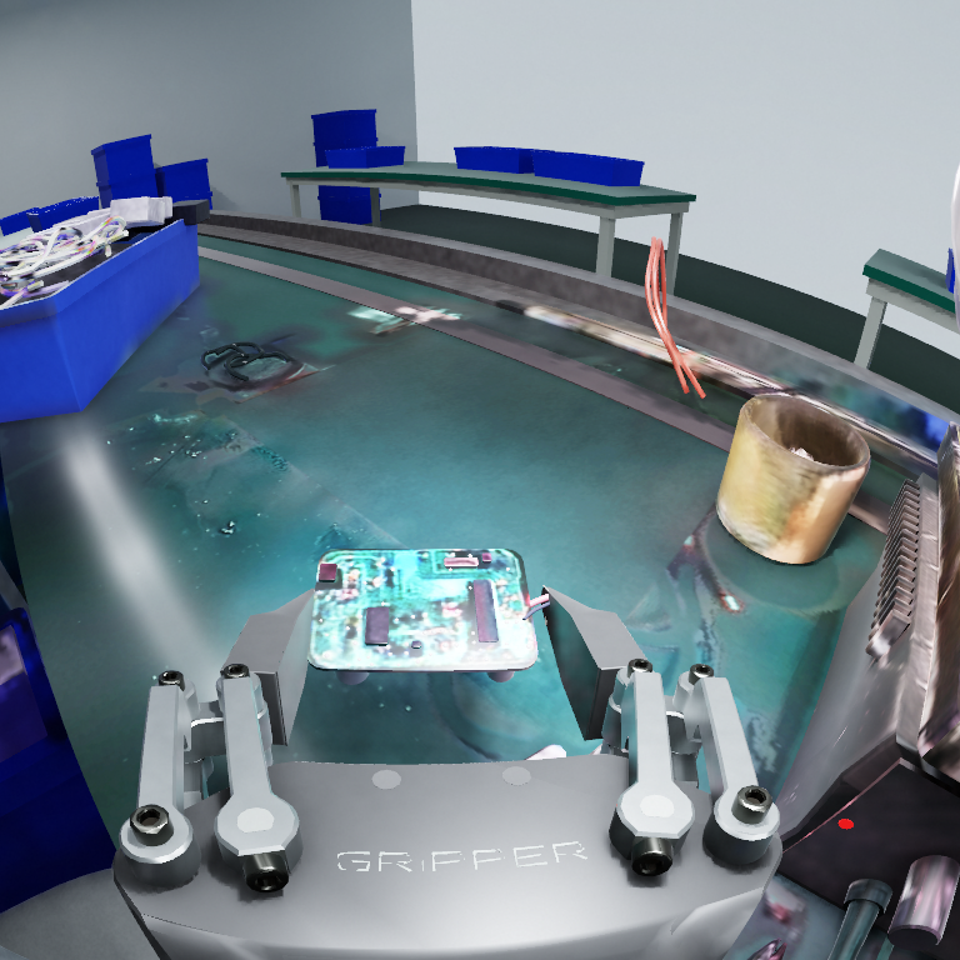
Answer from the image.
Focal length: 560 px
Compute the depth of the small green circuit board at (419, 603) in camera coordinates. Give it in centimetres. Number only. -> 16
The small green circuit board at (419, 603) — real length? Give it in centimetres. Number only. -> 6
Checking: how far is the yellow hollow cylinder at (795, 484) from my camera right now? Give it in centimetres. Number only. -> 22
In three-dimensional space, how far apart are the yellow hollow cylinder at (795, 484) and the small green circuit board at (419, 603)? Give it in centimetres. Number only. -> 20
